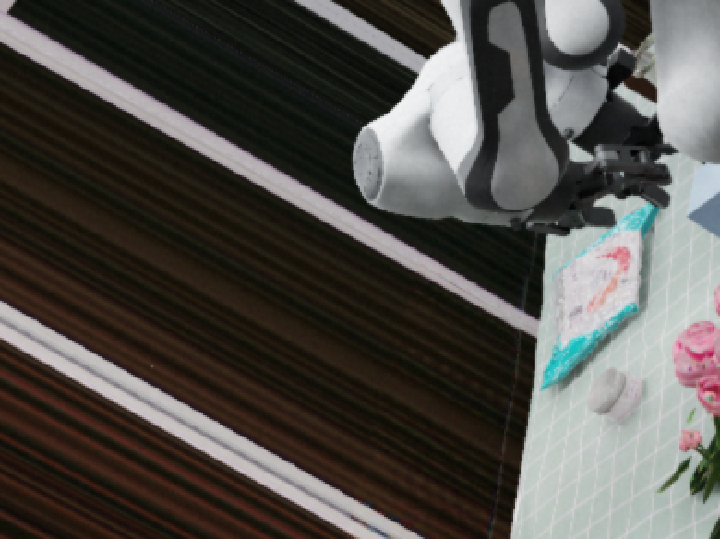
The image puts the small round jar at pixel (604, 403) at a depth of 1.82 m.
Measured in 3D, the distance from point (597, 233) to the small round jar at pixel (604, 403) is 0.48 m.
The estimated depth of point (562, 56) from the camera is 1.58 m.
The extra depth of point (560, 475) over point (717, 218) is 0.25 m.
